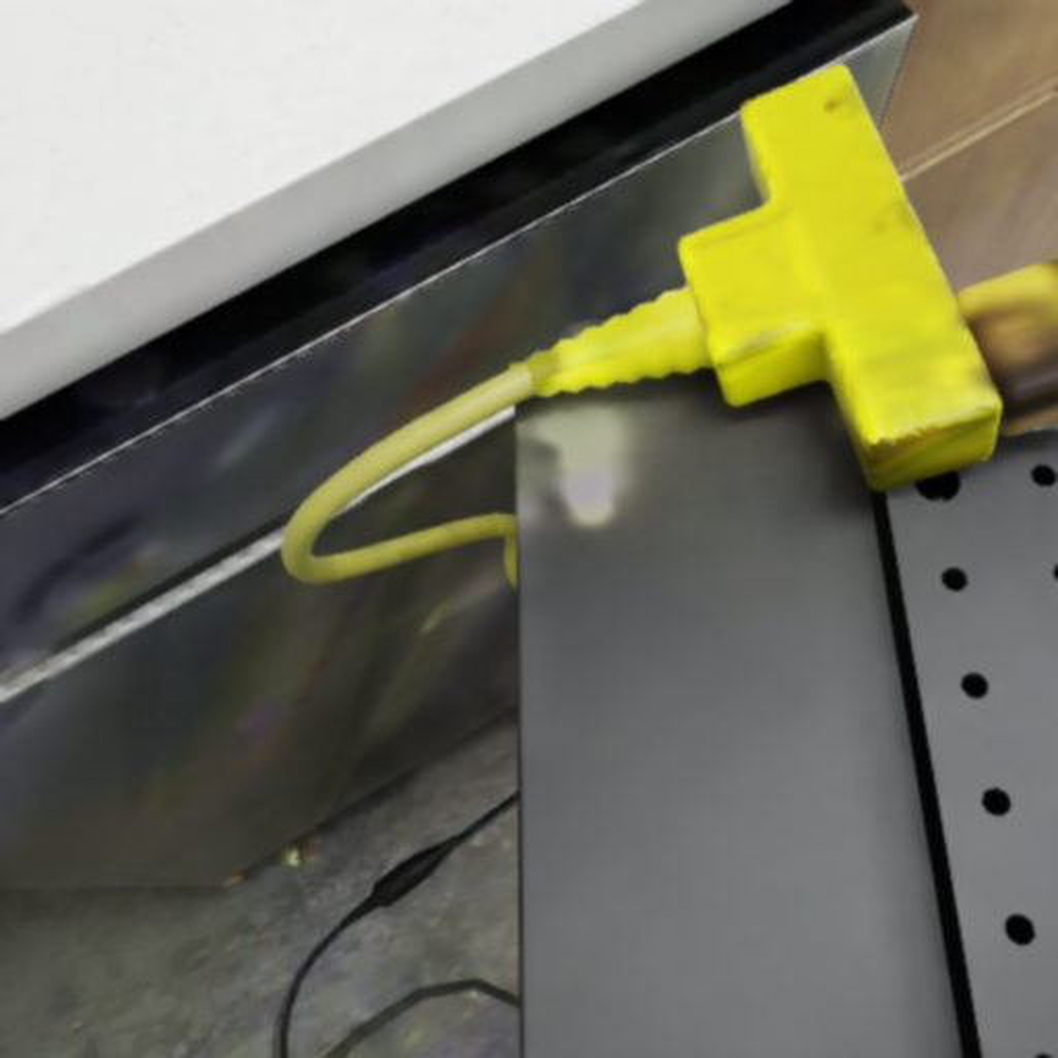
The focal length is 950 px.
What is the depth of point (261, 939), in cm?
103.0
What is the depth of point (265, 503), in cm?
39.2
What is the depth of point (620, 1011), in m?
0.208
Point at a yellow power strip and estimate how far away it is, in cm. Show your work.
Pixel: (782, 265)
Edge pixels: (694, 233), (970, 464)
Span in the image = sqrt((970 - 694)^2 + (464 - 233)^2) = 360 px
Real span ≈ 8.8 cm
Distance from the camera = focal length * real span / span in the image = 950 * 8.8 / 360 = 23.2 cm
